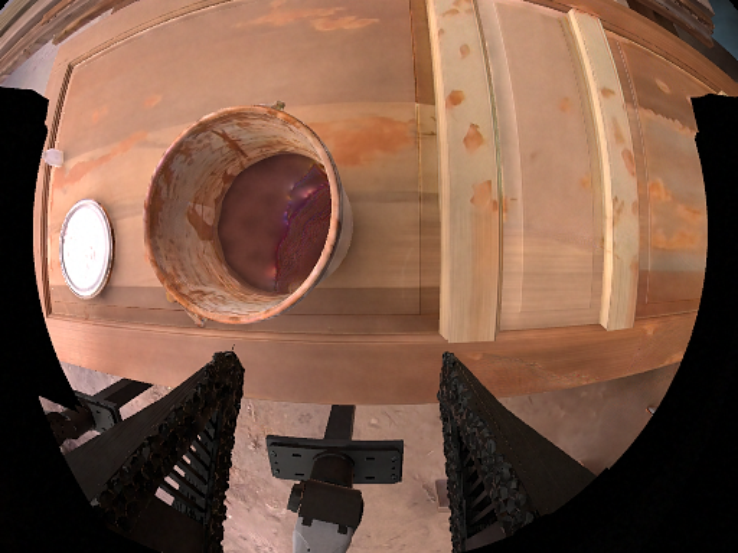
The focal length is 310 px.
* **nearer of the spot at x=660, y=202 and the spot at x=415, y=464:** spot at x=660, y=202
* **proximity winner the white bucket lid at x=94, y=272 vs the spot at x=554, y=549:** spot at x=554, y=549
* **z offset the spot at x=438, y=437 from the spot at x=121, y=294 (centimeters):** 86.8
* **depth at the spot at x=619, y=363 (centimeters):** 41.6
